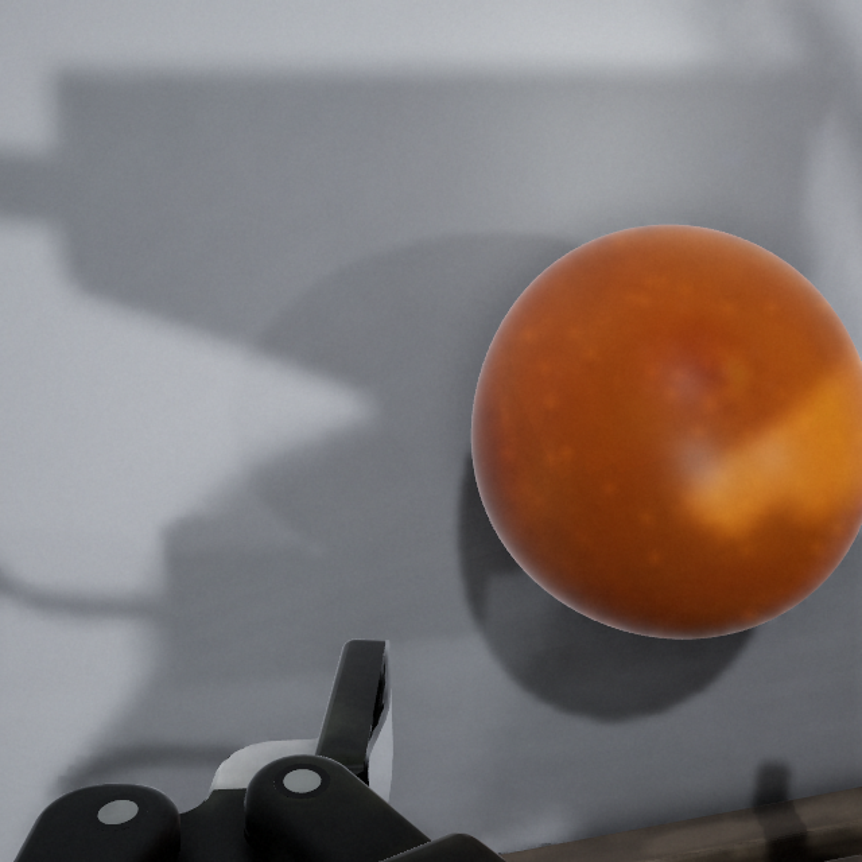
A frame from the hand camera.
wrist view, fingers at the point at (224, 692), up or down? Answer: Down.
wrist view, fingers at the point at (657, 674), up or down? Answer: Down.
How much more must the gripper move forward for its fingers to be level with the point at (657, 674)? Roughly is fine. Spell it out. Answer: Six centimetres.
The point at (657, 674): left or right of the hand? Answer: Right.
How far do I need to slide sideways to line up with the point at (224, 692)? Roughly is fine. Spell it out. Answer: Left by eight centimetres.
